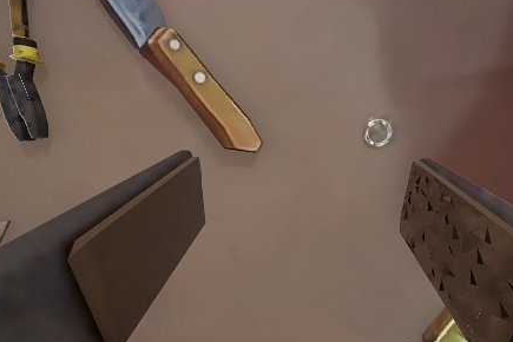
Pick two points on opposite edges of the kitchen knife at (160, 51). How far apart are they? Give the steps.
Actual size: about 3.1 cm
Edges: (148, 61), (181, 36)
Size in pixels = sqrt((181 - 148)^2 + (61 - 36)^2) = 41 px
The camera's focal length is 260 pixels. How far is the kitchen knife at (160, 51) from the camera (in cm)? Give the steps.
Depth = focal length * actual size / size in pixels = 260 * 3.1 / 41 = 19.7 cm
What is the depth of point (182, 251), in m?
0.074
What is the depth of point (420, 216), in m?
0.075
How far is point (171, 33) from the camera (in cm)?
19.7
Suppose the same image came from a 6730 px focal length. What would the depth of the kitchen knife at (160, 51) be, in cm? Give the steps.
Depth = focal length * actual size / size in pixels = 6730 * 3.1 / 41 = 508.9 cm
